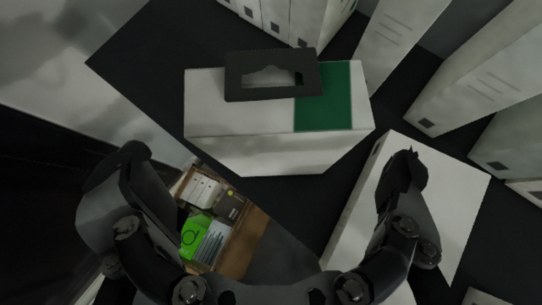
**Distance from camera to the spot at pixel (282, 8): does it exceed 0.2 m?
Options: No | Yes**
Yes

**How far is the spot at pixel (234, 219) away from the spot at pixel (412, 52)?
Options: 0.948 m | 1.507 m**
0.948 m

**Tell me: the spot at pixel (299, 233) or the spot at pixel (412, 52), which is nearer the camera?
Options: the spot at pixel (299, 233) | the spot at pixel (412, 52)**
the spot at pixel (299, 233)

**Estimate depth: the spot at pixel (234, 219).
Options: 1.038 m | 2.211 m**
1.038 m

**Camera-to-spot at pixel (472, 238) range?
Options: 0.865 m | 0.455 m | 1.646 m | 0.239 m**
0.239 m

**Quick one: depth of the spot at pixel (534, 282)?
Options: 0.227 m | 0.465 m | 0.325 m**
0.227 m

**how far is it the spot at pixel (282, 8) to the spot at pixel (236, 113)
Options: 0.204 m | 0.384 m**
0.204 m

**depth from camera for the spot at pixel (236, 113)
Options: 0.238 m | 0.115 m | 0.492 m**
0.115 m

